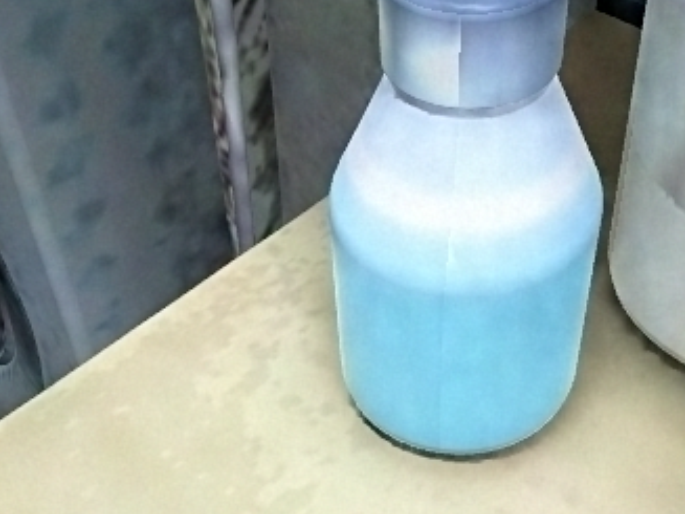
**Question:** Depth ordering question: the light blue bottle @ x=424, y=301 in front of the spot at x=38, y=187 relative to the camera? True or false?
**Answer:** True.

**Question:** Depth ordering question: the spot at x=271, y=22 in front of the spot at x=34, y=242 relative to the camera? True or false?
**Answer:** True.

**Question:** Depth ordering question: the spot at x=252, y=443 in front of the spot at x=294, y=135 relative to the camera? True or false?
**Answer:** True.

**Question:** Depth ordering question: the spot at x=51, y=49 in front of the spot at x=413, y=147 relative to the camera? True or false?
**Answer:** False.

